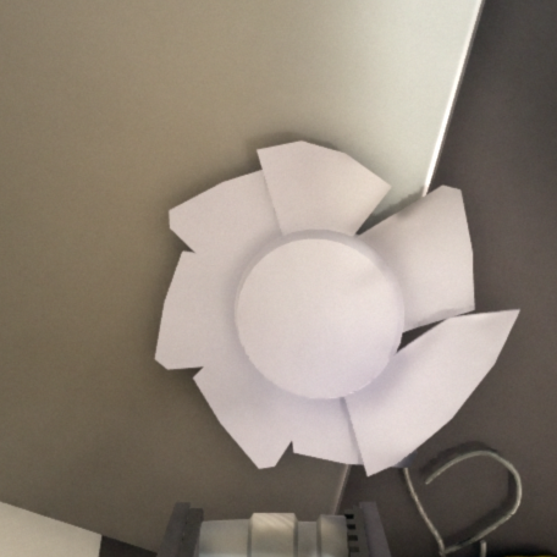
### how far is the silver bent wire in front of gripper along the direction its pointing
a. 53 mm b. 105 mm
a.

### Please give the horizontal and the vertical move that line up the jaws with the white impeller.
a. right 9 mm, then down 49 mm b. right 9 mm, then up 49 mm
b.

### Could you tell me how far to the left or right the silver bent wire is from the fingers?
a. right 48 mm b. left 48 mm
a.

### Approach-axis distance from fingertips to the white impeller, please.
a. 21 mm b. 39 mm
b.

